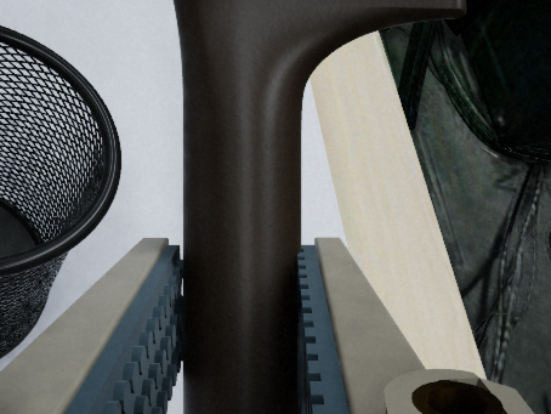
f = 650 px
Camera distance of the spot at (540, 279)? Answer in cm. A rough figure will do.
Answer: Around 148 centimetres.
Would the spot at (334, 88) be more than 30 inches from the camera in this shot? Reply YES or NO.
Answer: NO.
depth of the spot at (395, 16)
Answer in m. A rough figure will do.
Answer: Around 0.10 metres.
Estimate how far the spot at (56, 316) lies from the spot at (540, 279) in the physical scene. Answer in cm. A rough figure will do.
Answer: Around 140 centimetres.
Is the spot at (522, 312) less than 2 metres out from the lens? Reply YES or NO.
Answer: YES.
